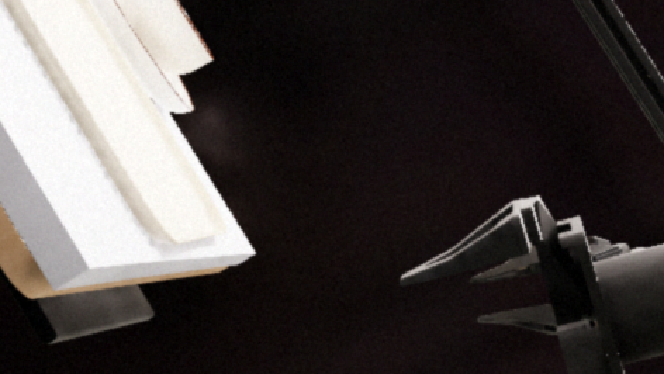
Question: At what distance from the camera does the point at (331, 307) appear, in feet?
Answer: 7.7 ft.

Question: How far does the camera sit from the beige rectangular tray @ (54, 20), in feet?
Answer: 3.9 ft.

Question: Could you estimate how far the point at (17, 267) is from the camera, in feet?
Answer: 2.6 ft.

